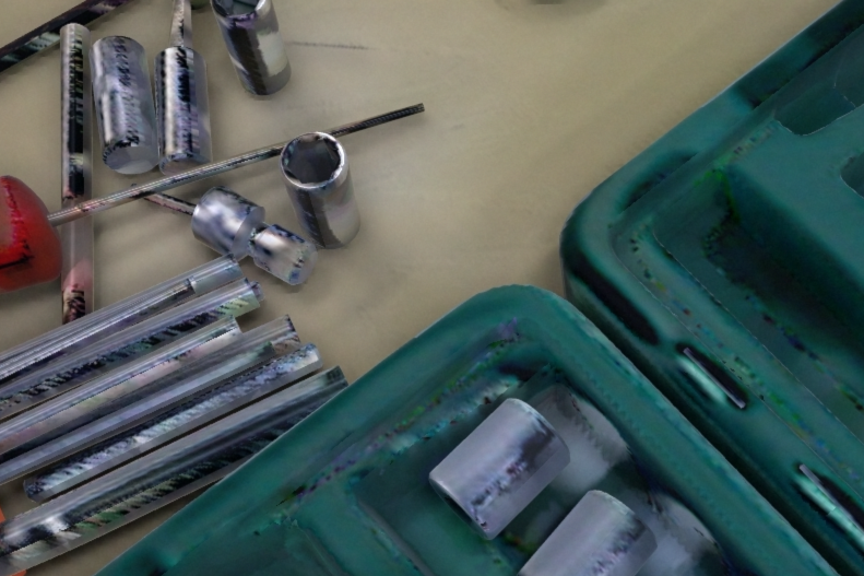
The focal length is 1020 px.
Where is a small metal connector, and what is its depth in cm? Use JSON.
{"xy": [280, 251], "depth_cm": 19.3}
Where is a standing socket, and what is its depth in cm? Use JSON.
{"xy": [236, 19], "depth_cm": 19.0}
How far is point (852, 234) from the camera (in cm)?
17.4
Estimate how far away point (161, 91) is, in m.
0.20
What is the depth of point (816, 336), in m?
0.18
